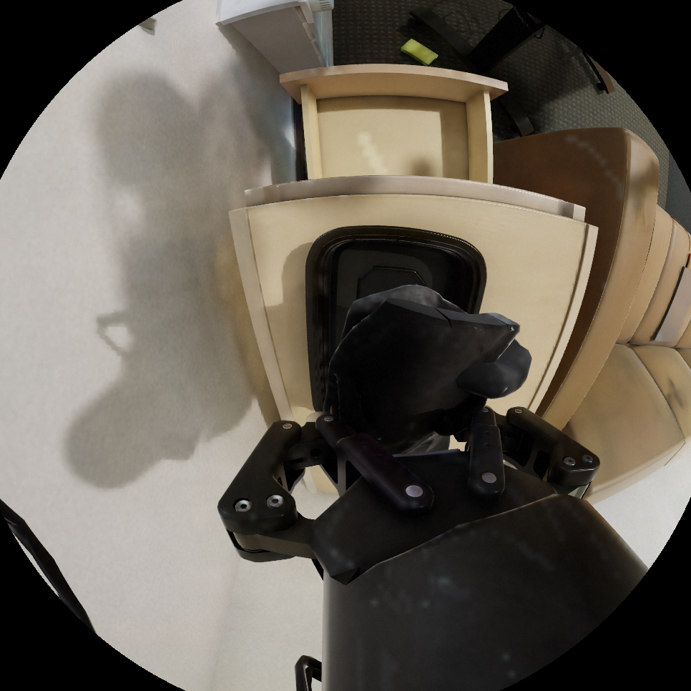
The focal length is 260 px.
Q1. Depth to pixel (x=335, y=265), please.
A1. around 9.3 inches

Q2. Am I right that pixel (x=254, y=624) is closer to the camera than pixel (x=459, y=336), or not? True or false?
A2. false

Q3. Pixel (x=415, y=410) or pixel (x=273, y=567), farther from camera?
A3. pixel (x=273, y=567)

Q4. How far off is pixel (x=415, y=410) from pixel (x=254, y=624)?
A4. around 20.3 inches

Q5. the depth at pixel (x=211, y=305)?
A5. around 13.3 inches

